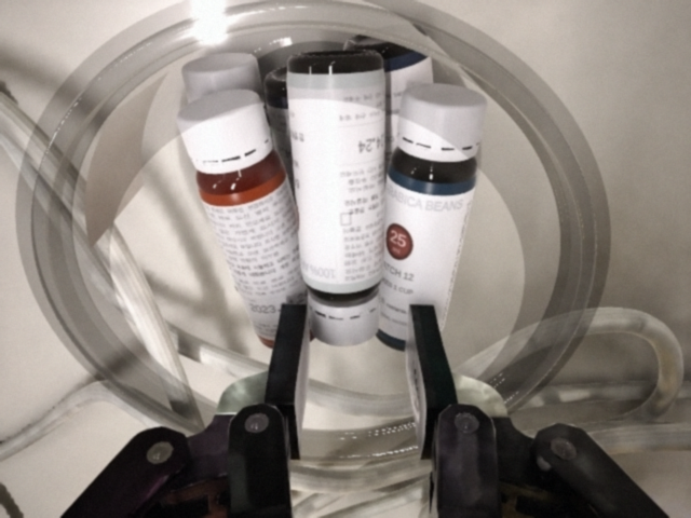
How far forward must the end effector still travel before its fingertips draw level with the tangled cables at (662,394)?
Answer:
0.033 m
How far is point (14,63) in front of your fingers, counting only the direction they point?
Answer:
0.049 m
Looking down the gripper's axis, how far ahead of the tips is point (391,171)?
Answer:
0.010 m
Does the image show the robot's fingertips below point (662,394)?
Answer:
No
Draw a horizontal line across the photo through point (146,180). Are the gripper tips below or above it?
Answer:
Below
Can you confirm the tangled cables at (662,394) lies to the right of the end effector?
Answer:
Yes
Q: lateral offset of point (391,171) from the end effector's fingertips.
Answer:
Right 0.009 m
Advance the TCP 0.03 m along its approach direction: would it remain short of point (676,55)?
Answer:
Yes
